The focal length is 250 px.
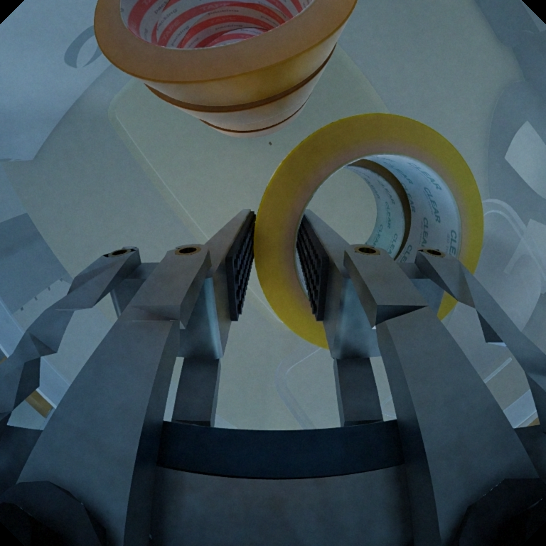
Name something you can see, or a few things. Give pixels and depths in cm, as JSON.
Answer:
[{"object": "yellow tape roll", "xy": [436, 226], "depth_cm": 12.1}]

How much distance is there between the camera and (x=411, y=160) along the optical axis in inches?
3.57

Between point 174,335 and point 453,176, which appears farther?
point 453,176

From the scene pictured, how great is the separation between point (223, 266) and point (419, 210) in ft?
0.435

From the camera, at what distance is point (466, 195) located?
9.3 centimetres

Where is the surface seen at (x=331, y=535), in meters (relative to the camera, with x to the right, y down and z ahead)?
(0.004, 0.019, 0.011)

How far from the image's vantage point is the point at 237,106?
94 mm

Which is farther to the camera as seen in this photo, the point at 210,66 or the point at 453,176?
the point at 453,176

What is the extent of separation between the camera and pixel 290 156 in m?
0.090

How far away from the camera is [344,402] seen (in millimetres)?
48

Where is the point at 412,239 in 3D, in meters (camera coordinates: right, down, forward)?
(0.093, -0.022, 0.151)

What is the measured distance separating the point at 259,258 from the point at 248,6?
162 mm

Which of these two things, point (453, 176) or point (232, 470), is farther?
point (453, 176)

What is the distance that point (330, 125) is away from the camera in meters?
0.085

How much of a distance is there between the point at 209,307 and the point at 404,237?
15.7 centimetres

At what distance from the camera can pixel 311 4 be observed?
4.8 cm

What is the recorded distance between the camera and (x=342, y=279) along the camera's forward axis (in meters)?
0.052

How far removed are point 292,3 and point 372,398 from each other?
173 mm
